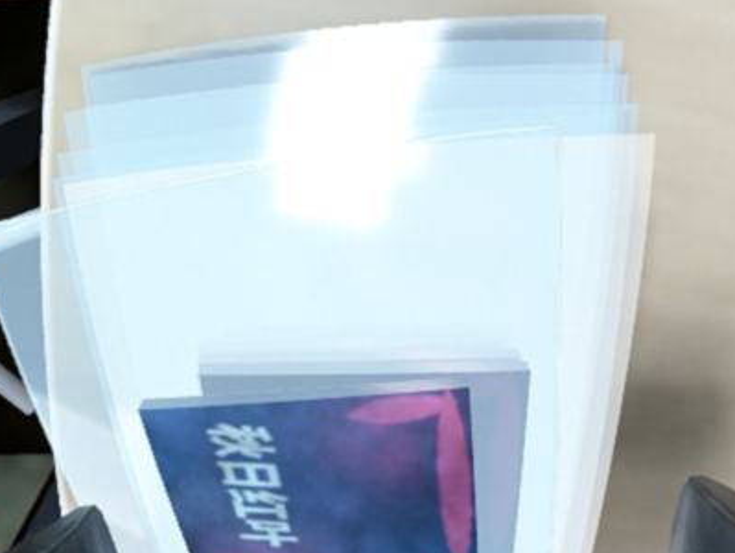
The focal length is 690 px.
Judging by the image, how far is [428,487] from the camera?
0.331 feet

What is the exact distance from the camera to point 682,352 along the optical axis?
0.121 metres

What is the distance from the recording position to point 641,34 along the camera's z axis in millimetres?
99

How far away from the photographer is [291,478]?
0.100 m

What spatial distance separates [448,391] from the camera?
0.094 metres

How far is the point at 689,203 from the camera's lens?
110mm

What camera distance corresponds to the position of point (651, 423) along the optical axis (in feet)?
0.418

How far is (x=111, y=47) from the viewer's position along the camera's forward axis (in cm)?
10.0

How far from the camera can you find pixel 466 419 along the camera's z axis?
96 millimetres
